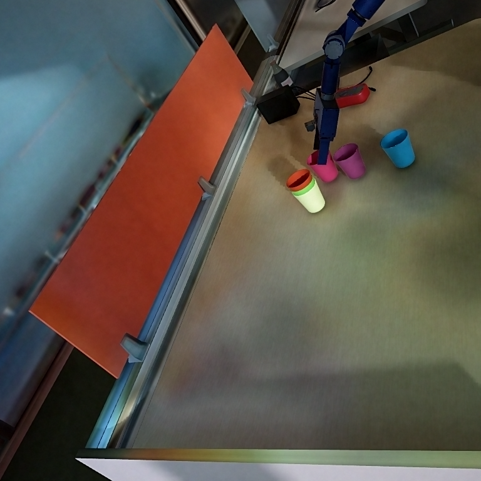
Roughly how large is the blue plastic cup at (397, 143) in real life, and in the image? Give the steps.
True size ≈ 10.4 cm
Edges: (389, 132), (412, 162)
Size in the image = sqrt((412 - 389)^2 + (162 - 132)^2) = 38 px
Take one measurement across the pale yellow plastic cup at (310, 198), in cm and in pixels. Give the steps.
True size ≈ 6.2 cm
Edges: (302, 204), (320, 192)
Size in the image = sqrt((320 - 302)^2 + (204 - 192)^2) = 22 px
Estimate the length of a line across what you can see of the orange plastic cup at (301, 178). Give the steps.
True size ≈ 7.8 cm
Edges: (287, 186), (311, 174)
Size in the image = sqrt((311 - 287)^2 + (186 - 174)^2) = 27 px
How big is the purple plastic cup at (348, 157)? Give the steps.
True size ≈ 10.4 cm
Edges: (342, 146), (358, 177)
Size in the image = sqrt((358 - 342)^2 + (177 - 146)^2) = 35 px
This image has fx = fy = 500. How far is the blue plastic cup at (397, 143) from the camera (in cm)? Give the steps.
Distance from the camera = focal length * true size / size in the image = 500 * 10.4 / 38 = 136.8 cm
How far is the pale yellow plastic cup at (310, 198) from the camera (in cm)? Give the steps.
Distance from the camera = focal length * true size / size in the image = 500 * 6.2 / 22 = 140.9 cm
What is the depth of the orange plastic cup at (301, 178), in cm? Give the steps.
Distance from the camera = focal length * true size / size in the image = 500 * 7.8 / 27 = 144.4 cm
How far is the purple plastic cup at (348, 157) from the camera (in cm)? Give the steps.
Distance from the camera = focal length * true size / size in the image = 500 * 10.4 / 35 = 148.6 cm
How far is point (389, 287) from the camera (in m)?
1.103
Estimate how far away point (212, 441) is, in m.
1.091
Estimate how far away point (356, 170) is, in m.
1.427
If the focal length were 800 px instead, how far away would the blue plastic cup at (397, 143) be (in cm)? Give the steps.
Distance from the camera = focal length * true size / size in the image = 800 * 10.4 / 38 = 218.9 cm
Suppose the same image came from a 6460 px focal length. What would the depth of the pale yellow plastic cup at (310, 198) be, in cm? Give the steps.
Distance from the camera = focal length * true size / size in the image = 6460 * 6.2 / 22 = 1820.5 cm
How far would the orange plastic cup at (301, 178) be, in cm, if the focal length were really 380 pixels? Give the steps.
Distance from the camera = focal length * true size / size in the image = 380 * 7.8 / 27 = 109.8 cm
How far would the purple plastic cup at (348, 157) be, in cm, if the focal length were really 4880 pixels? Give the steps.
Distance from the camera = focal length * true size / size in the image = 4880 * 10.4 / 35 = 1450.1 cm
